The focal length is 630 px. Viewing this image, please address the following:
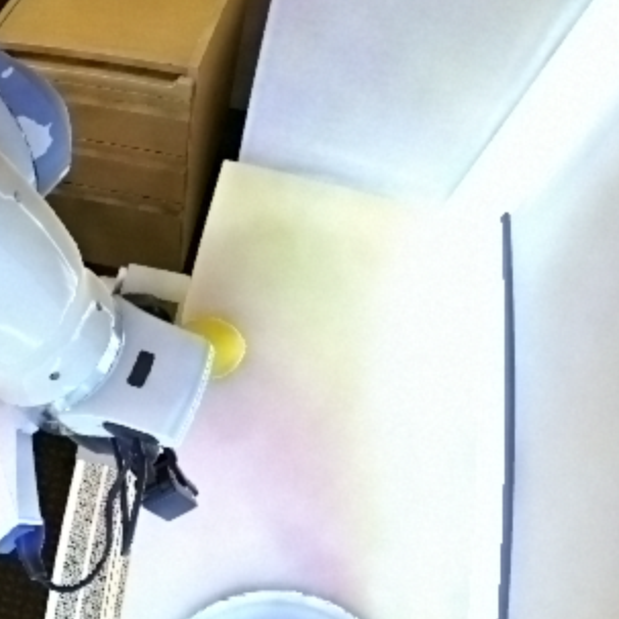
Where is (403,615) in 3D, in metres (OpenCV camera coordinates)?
(0.097, 0.319, 0.600)

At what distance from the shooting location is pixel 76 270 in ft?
0.95

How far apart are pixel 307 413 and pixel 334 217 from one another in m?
0.27

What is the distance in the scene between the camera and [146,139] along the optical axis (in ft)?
3.60

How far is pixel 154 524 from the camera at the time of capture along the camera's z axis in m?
0.60

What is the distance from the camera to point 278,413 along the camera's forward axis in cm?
68.0

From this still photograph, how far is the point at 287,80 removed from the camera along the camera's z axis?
0.70m

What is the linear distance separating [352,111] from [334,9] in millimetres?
147

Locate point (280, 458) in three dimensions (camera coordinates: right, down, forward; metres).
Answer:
(-0.031, 0.158, 0.656)

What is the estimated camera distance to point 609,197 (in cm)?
58.0

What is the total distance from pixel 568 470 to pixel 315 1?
1.731 feet

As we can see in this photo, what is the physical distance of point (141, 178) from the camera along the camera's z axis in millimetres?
1197

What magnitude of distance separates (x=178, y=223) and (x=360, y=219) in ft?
1.96

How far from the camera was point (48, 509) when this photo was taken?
128.0cm

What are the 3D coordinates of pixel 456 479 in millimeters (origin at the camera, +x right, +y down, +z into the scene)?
(167, 192, 686)

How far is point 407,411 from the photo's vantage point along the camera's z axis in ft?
2.34
